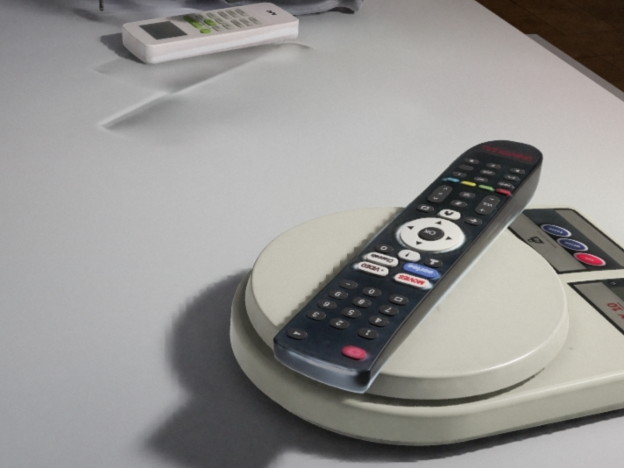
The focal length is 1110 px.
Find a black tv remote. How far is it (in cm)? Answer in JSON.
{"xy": [329, 344], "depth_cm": 44.3}
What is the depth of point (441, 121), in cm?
77.4
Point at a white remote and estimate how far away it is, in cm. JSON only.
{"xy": [202, 32], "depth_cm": 87.1}
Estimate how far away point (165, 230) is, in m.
0.63
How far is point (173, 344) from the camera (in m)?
0.53
